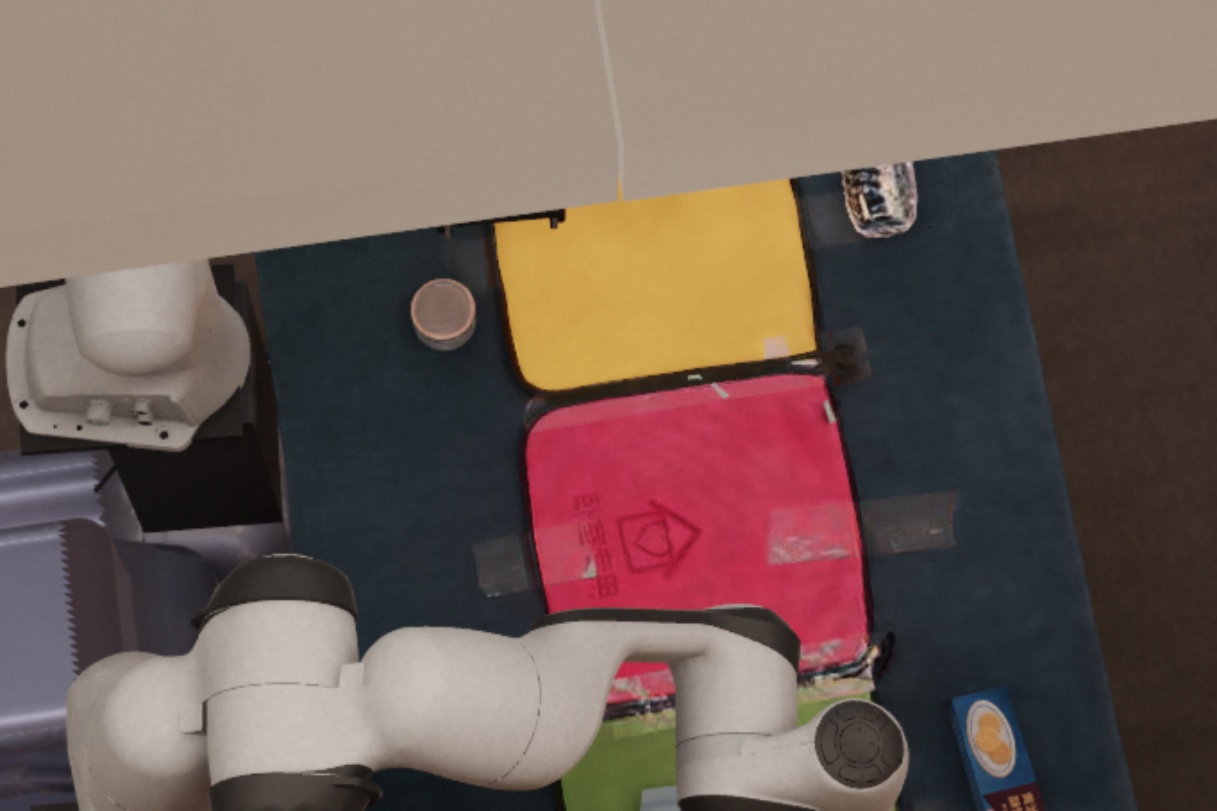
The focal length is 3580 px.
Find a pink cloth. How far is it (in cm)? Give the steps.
Pixel: (617, 484)
Opposite edges: (530, 421), (955, 544)
Apparent size = √((955 - 530)² + (544 - 421)²) = 442 px
Physical size ≈ 41.0 cm
Depth = focal length · physical size / apparent size = 3580 · 41.0 / 442 = 332.1 cm
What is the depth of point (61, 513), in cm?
363.8
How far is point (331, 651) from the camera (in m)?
2.559
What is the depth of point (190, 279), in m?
2.984
